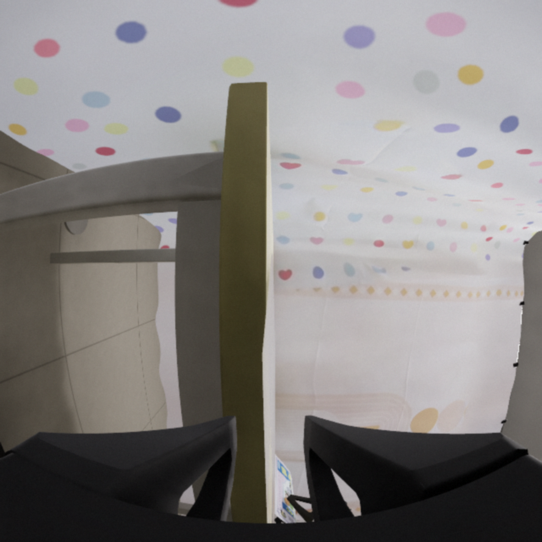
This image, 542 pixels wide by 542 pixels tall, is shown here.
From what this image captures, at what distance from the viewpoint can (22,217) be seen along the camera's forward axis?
177 mm

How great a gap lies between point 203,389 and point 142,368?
1.422 meters

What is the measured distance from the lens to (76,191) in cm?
17.5

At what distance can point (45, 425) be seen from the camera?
553 millimetres

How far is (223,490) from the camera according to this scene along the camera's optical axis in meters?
0.061

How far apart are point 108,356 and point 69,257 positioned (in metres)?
0.551

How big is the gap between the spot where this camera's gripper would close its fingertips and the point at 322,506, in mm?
37

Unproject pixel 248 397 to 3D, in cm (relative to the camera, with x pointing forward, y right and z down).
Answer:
(13.5, -1.2, 6.9)

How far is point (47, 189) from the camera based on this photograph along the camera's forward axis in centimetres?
17.7

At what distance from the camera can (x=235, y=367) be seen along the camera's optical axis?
136mm

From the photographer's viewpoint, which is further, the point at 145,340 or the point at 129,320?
the point at 145,340

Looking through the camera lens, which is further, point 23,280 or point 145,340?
point 145,340

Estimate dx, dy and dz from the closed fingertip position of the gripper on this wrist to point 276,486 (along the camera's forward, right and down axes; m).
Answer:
(0.333, 0.011, 0.375)

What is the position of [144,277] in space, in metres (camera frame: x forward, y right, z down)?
(1.424, -0.724, 0.036)

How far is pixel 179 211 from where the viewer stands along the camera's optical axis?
0.181 m

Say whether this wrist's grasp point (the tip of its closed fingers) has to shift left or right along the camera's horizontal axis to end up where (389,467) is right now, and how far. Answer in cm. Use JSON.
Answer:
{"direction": "right", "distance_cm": 1.6}

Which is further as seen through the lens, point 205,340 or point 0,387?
point 0,387

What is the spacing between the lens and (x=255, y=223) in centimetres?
13.9

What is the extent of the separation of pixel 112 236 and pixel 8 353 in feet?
2.370

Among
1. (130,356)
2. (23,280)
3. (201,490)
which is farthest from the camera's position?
(130,356)

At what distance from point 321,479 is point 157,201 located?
0.188m

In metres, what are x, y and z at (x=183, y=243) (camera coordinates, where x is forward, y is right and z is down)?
(0.180, -0.061, -0.019)

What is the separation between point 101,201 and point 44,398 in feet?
2.844

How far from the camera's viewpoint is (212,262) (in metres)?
0.179

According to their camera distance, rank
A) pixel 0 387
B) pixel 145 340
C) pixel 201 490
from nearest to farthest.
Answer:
1. pixel 201 490
2. pixel 0 387
3. pixel 145 340

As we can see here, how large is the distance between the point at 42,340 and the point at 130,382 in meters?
0.660

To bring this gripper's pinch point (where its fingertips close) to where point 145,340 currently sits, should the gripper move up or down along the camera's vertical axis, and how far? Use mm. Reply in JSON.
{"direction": "down", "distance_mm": 337}
